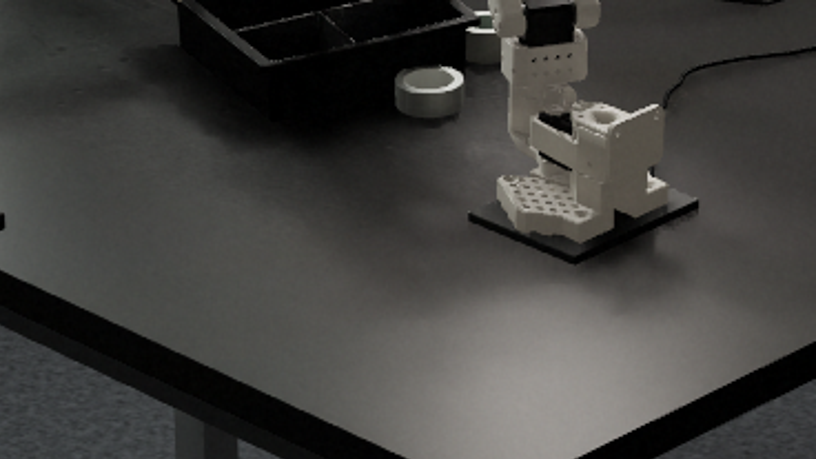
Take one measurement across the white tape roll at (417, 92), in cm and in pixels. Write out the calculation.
True span ≈ 4.7 cm
Edge pixels: (394, 92), (463, 92)
Apparent span = 463 − 394 = 69 px
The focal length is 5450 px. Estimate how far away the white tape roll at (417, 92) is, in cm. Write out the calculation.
Distance = focal length × true span ÷ apparent span = 5450 × 4.7 ÷ 69 = 371.2 cm
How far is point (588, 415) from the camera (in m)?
3.368
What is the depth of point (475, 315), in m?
3.496
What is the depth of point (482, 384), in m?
3.411
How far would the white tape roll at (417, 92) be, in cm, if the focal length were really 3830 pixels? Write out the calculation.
Distance = focal length × true span ÷ apparent span = 3830 × 4.7 ÷ 69 = 260.9 cm
